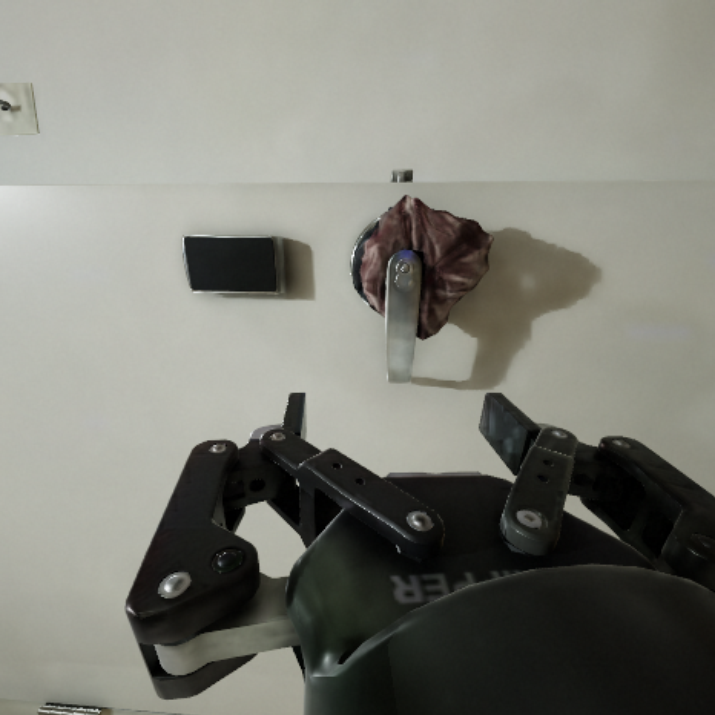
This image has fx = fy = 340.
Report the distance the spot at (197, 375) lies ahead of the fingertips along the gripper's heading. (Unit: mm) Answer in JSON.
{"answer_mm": 215}
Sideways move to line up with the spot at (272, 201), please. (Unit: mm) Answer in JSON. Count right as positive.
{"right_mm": -80}
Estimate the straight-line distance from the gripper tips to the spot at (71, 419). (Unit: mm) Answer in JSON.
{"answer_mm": 444}
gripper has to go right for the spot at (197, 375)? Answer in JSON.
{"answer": false}
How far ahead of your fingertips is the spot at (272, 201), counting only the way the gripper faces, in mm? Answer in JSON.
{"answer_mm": 205}
